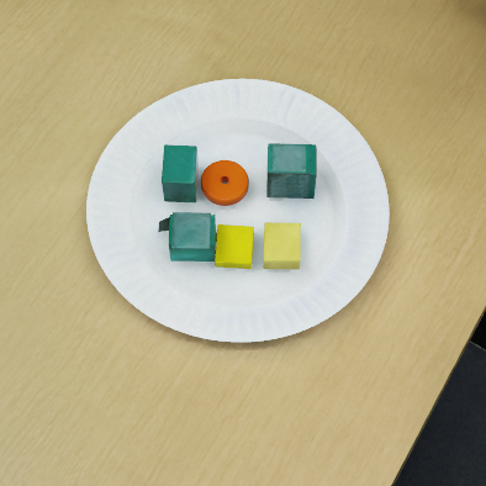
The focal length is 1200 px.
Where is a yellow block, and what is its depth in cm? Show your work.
Location: (289, 247)
Opposite edges: (281, 268), (283, 222)
Size in pixels = √((283 − 281)² + (268 − 222)²) = 46 px
Real size ≈ 3.6 cm
Distance from the camera = focal length × real size / size in pixels = 1200 × 3.6 / 46 = 93.9 cm
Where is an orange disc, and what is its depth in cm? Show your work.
Location: (226, 168)
Opposite edges: (201, 183), (248, 183)
Size in pixels = 248 − 201 = 47 px
Real size ≈ 3.6 cm
Distance from the camera = focal length × real size / size in pixels = 1200 × 3.6 / 47 = 91.9 cm
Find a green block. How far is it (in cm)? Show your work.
Location: (185, 186)
Opposite edges: (180, 145), (180, 201)
Size in pixels = 201 − 145 = 56 px
Real size ≈ 4.4 cm
Distance from the camera = focal length × real size / size in pixels = 1200 × 4.4 / 56 = 94.3 cm
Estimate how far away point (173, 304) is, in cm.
87.9
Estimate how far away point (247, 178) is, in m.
0.930
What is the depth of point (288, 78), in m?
0.988
